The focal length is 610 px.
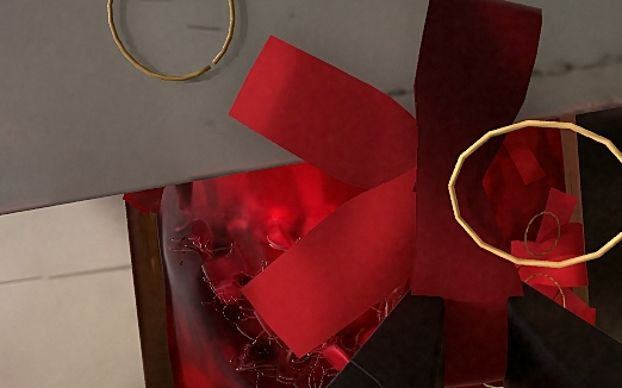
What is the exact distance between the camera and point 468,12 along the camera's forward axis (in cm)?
9.0

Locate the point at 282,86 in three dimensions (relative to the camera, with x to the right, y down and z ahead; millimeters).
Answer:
(-5, -20, 115)

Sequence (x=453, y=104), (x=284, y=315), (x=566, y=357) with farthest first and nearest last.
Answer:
(x=284, y=315) > (x=453, y=104) > (x=566, y=357)

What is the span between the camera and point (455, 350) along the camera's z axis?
0.310ft

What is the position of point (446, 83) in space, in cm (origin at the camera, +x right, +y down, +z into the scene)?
(2.1, -1.7, 9.2)

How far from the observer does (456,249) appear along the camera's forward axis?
0.095m

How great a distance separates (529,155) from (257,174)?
14.8 centimetres

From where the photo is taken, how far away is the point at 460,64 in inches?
3.59

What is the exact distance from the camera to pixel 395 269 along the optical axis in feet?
0.352

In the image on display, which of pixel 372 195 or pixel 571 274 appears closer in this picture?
pixel 372 195

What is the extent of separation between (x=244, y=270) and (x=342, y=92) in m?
0.247

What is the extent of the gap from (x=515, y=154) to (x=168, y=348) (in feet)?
0.882

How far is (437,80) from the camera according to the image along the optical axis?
0.093 meters

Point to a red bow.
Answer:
(420,183)

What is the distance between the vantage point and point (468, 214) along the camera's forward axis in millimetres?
96

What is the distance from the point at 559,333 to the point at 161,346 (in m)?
0.392

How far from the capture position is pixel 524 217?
0.334m

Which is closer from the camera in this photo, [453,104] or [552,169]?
[453,104]
